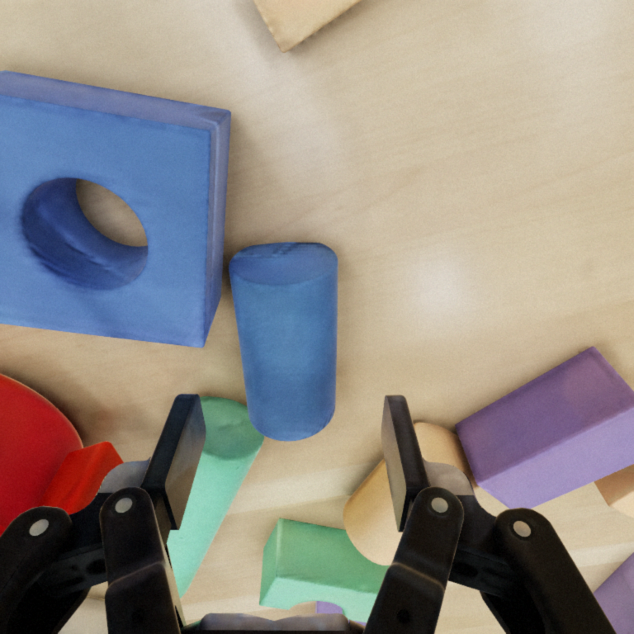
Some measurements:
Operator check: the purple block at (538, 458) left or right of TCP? Right, no doubt.
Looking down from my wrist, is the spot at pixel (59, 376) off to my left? yes
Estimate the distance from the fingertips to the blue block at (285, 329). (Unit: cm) About 2.6 cm straight-line.
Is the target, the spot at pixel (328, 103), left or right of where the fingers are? From what I can see, right.
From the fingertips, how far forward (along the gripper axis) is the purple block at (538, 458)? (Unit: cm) 1.2 cm ahead.
